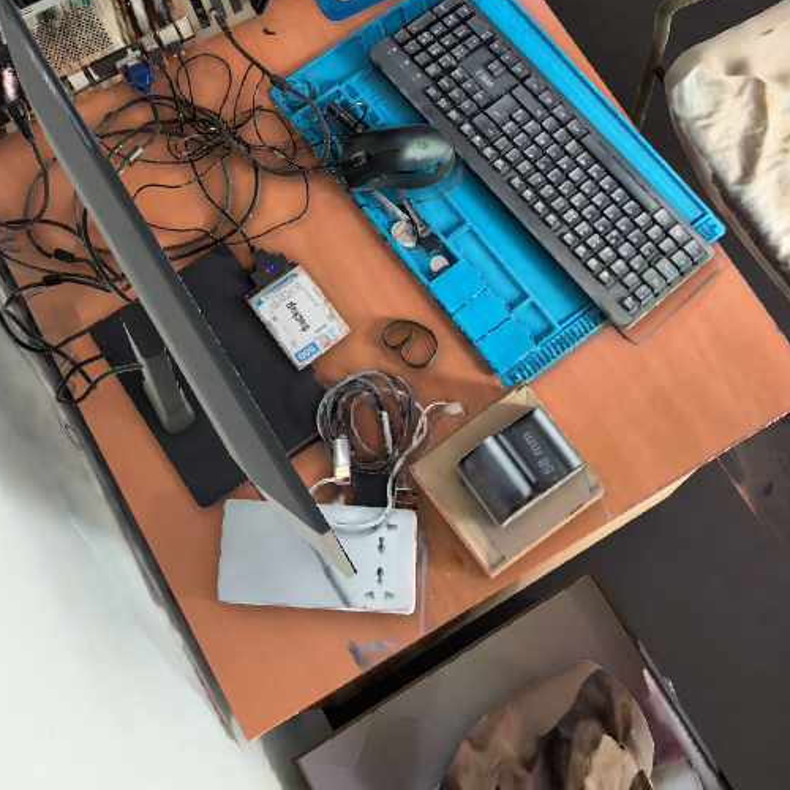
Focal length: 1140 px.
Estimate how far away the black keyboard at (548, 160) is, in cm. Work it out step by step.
Real size ≈ 43.0 cm
Endpoints: (416, 17), (669, 292)
Size in pixels = √((669 − 416)² + (292 − 17)²) = 374 px
Distance = focal length × real size / size in pixels = 1140 × 43.0 / 374 = 131.1 cm
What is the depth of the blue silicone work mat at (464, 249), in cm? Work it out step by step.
Real size ≈ 13.0 cm
Endpoints: (422, 284), (511, 211)
Size in pixels = √((511 − 422)² + (284 − 211)²) = 115 px
Distance = focal length × real size / size in pixels = 1140 × 13.0 / 115 = 128.9 cm
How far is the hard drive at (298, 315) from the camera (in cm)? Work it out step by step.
Real size ≈ 13.0 cm
Endpoints: (254, 258), (324, 350)
Size in pixels = √((324 − 254)² + (350 − 258)²) = 116 px
Distance = focal length × real size / size in pixels = 1140 × 13.0 / 116 = 127.8 cm
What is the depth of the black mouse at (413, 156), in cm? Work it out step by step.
Real size ≈ 12.7 cm
Endpoints: (339, 158), (455, 155)
Size in pixels = √((455 − 339)² + (158 − 155)²) = 116 px
Distance = focal length × real size / size in pixels = 1140 × 12.7 / 116 = 124.8 cm
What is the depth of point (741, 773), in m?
1.761
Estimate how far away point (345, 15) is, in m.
1.346
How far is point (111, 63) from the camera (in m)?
1.297
